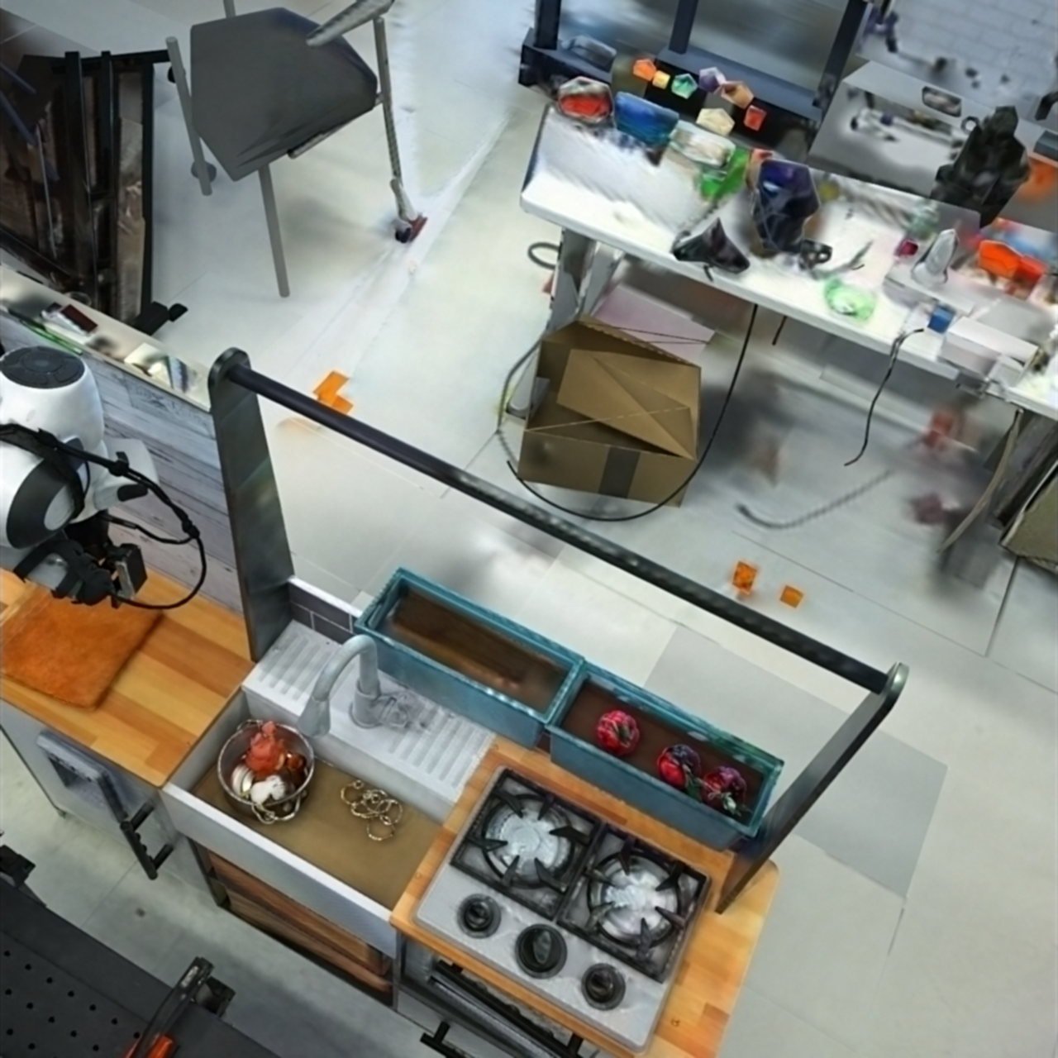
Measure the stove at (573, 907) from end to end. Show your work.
True span ≈ 29.8 cm
Opposite edges: (454, 840), (678, 967)
Span in pixels = √((678 − 454)² + (967 − 840)²) = 257 px
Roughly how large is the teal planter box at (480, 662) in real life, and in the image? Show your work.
True span ≈ 26.1 cm
Opposite edges: (369, 604), (559, 704)
Span in pixels = √((559 − 369)² + (704 − 604)²) = 215 px
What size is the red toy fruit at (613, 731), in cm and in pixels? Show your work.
True span ≈ 4.7 cm
Opposite edges: (598, 724), (635, 742)
Span in pixels = √((635 − 598)² + (742 − 724)²) = 41 px
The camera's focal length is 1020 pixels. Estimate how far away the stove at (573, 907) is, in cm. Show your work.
Distance = focal length × true span / span in pixels = 1020 × 29.8 / 257 = 118.3 cm
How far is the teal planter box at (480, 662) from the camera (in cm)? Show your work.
Distance = focal length × true span / span in pixels = 1020 × 26.1 / 215 = 123.8 cm
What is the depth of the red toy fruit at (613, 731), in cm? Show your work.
Distance = focal length × true span / span in pixels = 1020 × 4.7 / 41 = 116.9 cm
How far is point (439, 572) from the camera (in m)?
2.185
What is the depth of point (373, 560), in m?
2.184
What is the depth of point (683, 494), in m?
2.326
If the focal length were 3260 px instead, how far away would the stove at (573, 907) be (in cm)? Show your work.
Distance = focal length × true span / span in pixels = 3260 × 29.8 / 257 = 378.0 cm
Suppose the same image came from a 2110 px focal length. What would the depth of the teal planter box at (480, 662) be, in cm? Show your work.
Distance = focal length × true span / span in pixels = 2110 × 26.1 / 215 = 256.1 cm
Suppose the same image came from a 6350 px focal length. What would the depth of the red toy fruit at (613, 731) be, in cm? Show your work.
Distance = focal length × true span / span in pixels = 6350 × 4.7 / 41 = 727.9 cm
